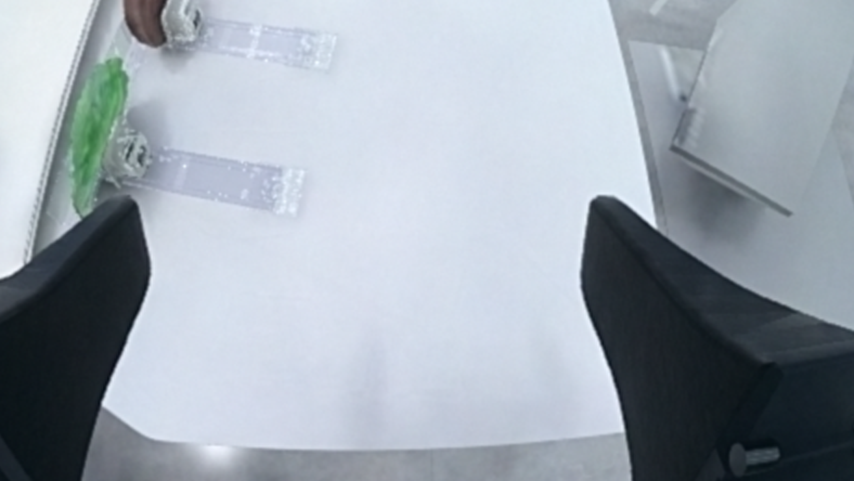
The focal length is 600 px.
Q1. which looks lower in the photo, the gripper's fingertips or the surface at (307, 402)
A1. The surface at (307, 402).

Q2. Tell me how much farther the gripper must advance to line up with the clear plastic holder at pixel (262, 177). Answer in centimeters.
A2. Approx. 26 cm.

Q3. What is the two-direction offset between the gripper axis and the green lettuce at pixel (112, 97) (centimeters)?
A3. Left: 18 cm; down: 7 cm.

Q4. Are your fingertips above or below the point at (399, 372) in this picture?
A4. Above.

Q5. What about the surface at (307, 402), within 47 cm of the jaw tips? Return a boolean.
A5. True

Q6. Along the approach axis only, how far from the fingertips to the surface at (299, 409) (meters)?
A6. Approx. 0.14 m.

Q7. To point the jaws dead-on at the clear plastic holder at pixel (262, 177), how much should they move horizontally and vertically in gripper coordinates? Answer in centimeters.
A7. Left: 9 cm; down: 14 cm.

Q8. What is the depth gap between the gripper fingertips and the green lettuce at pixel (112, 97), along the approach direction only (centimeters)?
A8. Approx. 25 cm.

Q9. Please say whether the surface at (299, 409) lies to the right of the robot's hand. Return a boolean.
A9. False

